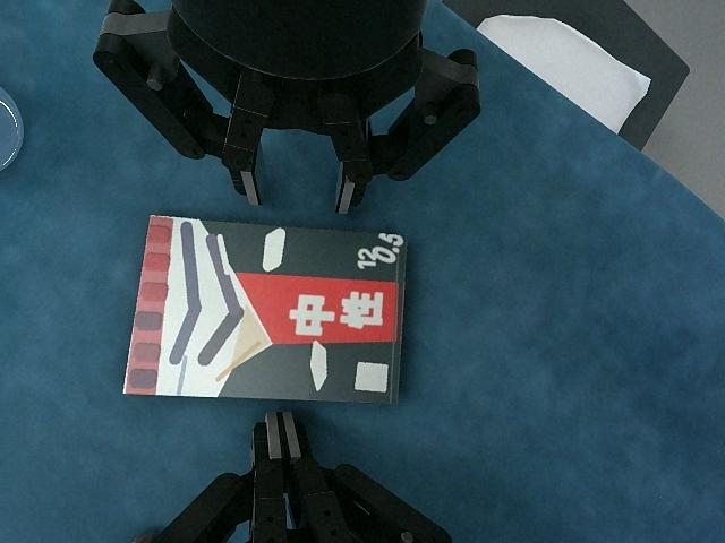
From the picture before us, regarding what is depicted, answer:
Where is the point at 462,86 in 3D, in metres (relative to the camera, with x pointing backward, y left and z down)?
(-0.148, -0.036, -0.067)

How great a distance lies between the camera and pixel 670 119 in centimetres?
116.9

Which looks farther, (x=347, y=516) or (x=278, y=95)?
(x=347, y=516)

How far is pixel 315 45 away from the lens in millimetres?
97

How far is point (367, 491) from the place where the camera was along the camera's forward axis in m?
0.18

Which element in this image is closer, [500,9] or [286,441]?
[286,441]

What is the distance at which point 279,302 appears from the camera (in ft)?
0.74

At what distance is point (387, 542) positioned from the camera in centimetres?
17.5

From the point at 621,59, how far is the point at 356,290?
2.675 ft

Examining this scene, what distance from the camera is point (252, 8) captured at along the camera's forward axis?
3.49 inches

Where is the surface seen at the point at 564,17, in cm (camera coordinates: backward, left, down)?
(-74.1, -36.7, -46.2)

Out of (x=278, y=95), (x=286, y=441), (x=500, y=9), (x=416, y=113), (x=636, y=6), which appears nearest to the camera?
(x=278, y=95)

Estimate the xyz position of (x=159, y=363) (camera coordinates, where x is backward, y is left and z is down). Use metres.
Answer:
(-0.216, 0.107, 0.049)

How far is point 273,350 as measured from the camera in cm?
22.3

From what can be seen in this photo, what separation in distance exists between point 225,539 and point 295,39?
0.19 meters

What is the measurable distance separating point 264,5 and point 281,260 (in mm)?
151

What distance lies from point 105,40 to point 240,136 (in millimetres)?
50

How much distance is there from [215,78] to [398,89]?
63mm

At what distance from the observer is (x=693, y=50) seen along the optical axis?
3.902 feet

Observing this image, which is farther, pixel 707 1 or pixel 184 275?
pixel 707 1

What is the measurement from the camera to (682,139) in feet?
3.84

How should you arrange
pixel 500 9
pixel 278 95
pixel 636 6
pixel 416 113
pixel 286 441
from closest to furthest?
pixel 278 95, pixel 416 113, pixel 286 441, pixel 500 9, pixel 636 6
